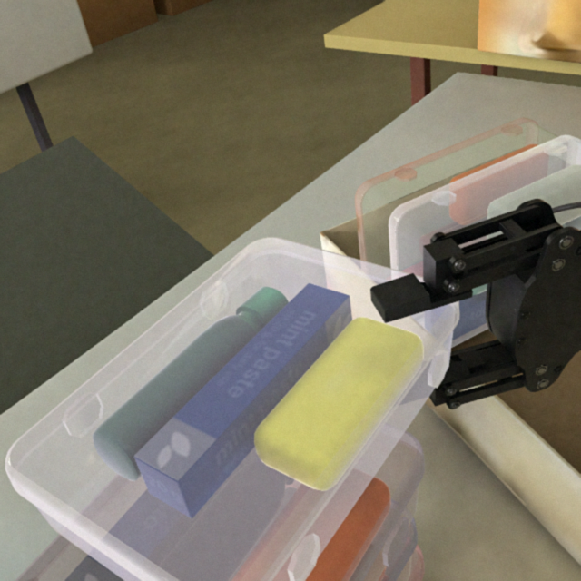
From the lens, the surface at [536, 285] is about 11 inches away.
The range from the camera to the packed clear tub at [191, 487] is 8 inches.
The distance between the lens and the surface at [521, 38] is 32 inches.
Taking the surface at [118, 346] as the reference, the surface at [132, 233] is farther away by 10 inches.
The depth of the surface at [482, 513] is 15 inches.
In the depth comparison of the surface at [494, 415] and the surface at [460, 355], the closer one is the surface at [460, 355].
Going straight from the surface at [132, 233] to the packed clear tub at [191, 487] covers 24 inches.
